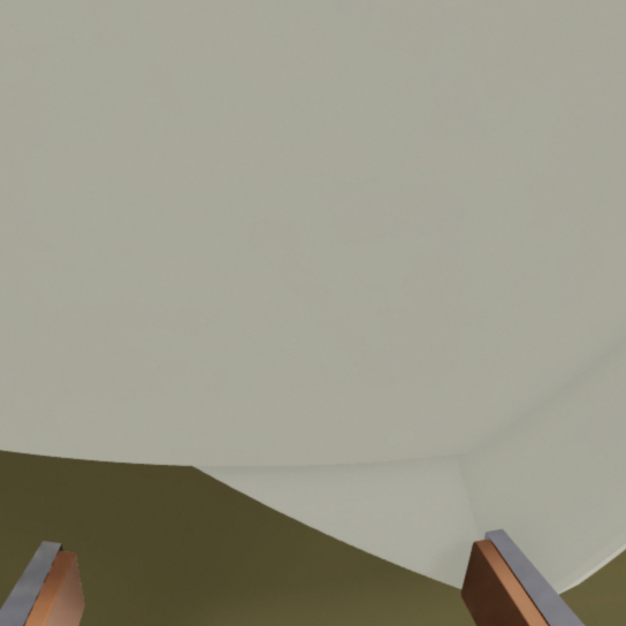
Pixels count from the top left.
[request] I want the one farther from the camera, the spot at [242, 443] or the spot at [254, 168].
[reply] spot at [242, 443]
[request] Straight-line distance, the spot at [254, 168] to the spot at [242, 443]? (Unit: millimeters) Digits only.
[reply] 56
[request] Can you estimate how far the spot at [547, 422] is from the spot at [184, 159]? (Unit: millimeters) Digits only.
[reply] 89
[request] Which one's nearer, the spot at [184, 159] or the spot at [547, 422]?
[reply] spot at [184, 159]
